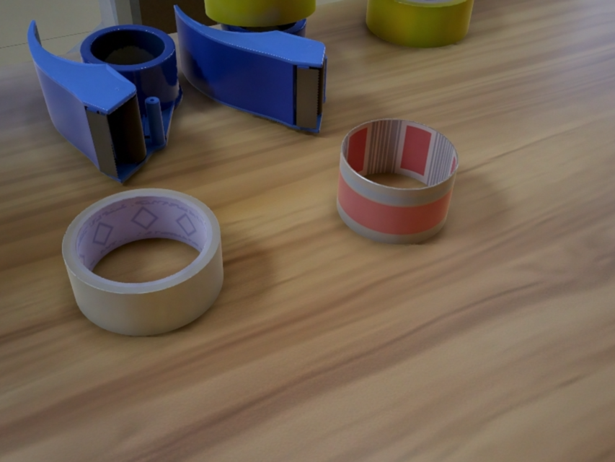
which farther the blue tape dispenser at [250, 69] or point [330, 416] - The blue tape dispenser at [250, 69].
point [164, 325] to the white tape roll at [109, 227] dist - 8 cm.
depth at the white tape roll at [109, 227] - 44 cm.
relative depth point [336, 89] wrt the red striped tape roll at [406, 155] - 10 cm.
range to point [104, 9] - 120 cm.
